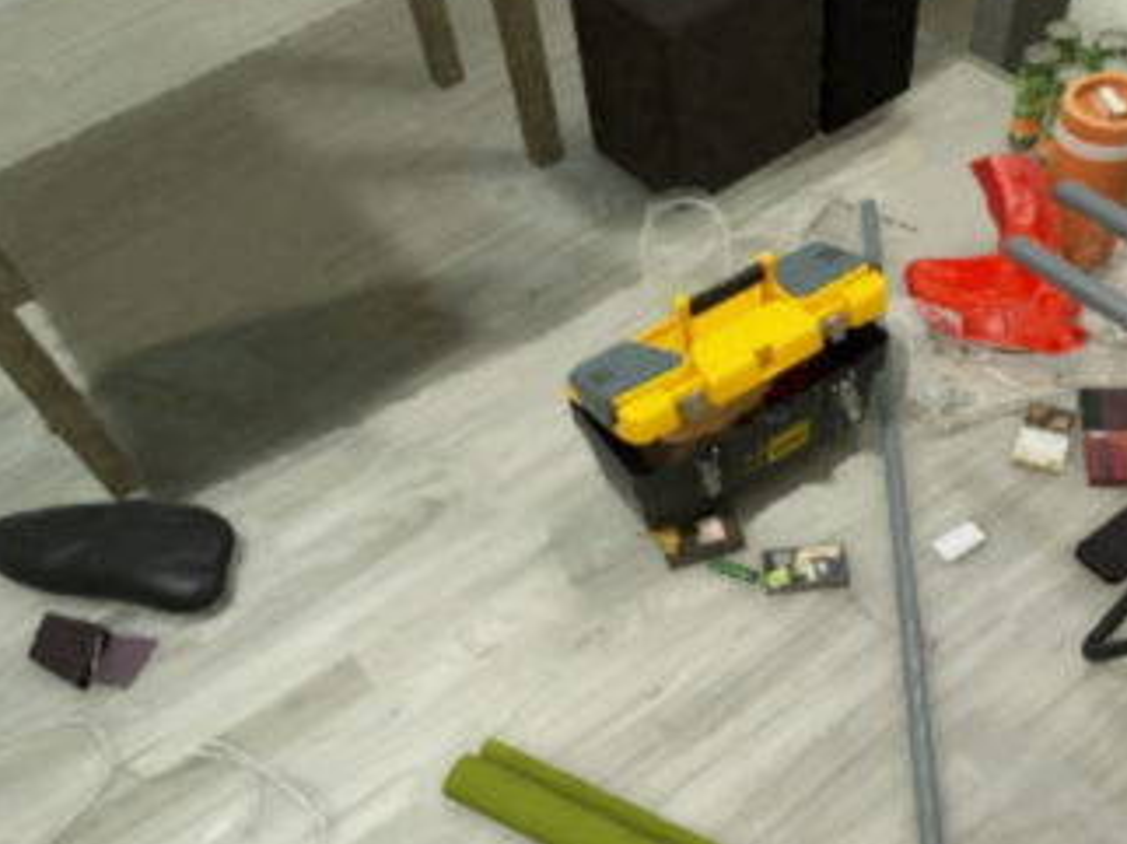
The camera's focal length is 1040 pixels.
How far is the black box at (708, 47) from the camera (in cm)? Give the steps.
Physical span ≈ 35.9 cm
Opposite edges: (578, 47), (818, 47)
Span in the image = 818 - 578 = 240 px
Distance = focal length × physical span / span in the image = 1040 × 35.9 / 240 = 155.6 cm
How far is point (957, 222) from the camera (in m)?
1.554
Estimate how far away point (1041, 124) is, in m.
1.584
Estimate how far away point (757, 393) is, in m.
1.232
